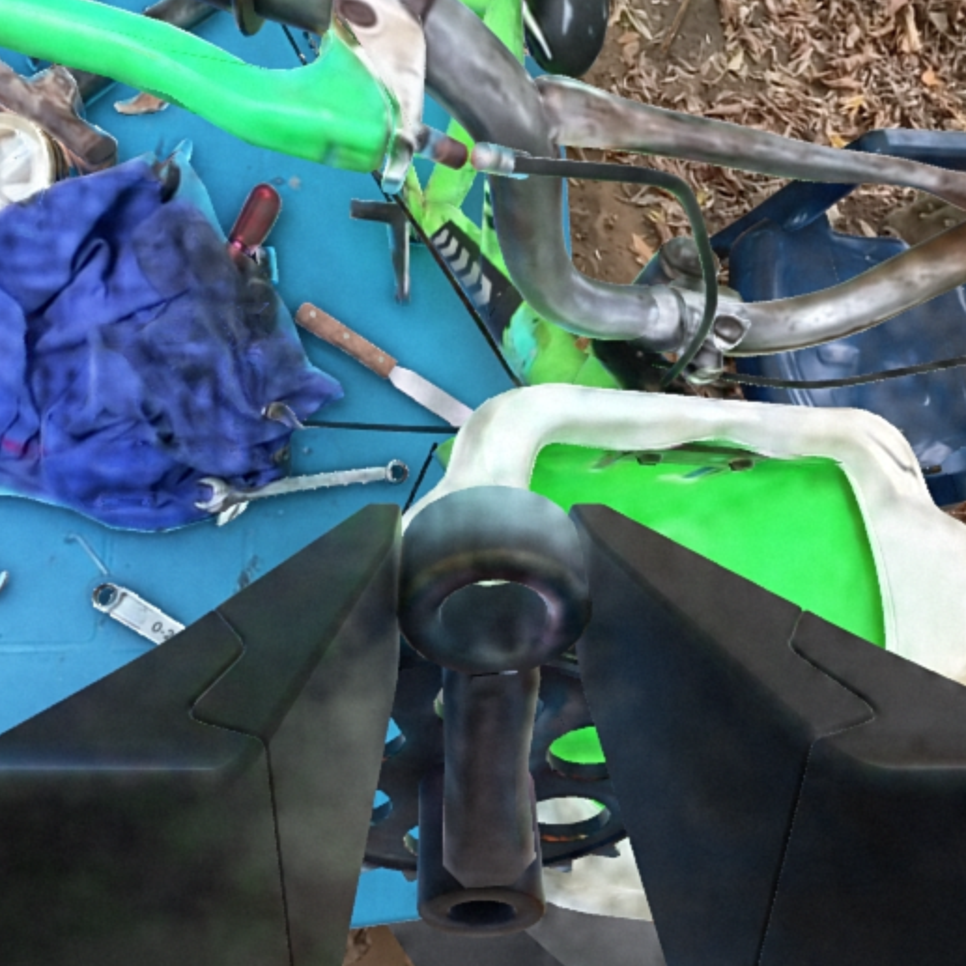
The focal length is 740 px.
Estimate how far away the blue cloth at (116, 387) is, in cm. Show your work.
Real span ≈ 23.8 cm
Edge pixels: (46, 188), (166, 530)
Apparent span = √((166 - 46)² + (530 - 188)²) = 362 px
Distance = focal length · real span / apparent span = 740 · 23.8 / 362 = 48.7 cm
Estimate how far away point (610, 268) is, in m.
1.520
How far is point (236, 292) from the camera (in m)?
0.532
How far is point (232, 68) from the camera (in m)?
0.142
